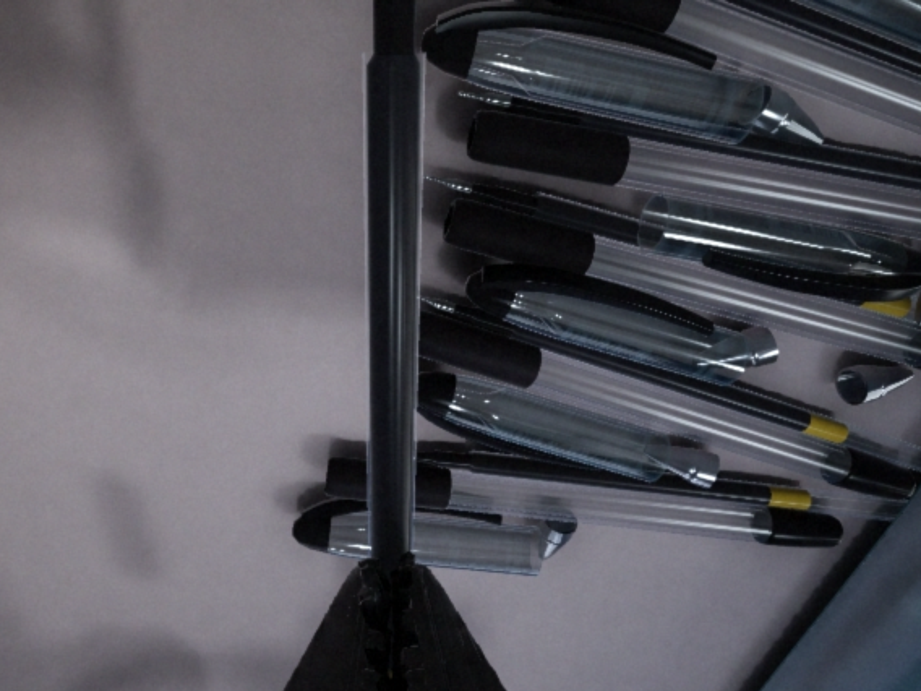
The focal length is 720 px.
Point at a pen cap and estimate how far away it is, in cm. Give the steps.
Position in the image: (501, 44)
Endpoints: (429, 27), (763, 101)
Apparent size = sqrt((763 - 429)**2 + (101 - 27)**2) = 342 px
Real size ~ 5.9 cm
Distance = focal length * real size / apparent size = 720 * 5.9 / 342 = 12.4 cm
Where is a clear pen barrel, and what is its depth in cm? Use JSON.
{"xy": [745, 30], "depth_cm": 12.1}
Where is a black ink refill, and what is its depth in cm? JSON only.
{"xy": [391, 252], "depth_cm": 6.9}
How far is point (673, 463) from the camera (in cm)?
16.6
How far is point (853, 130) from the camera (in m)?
0.139
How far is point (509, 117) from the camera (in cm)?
13.0
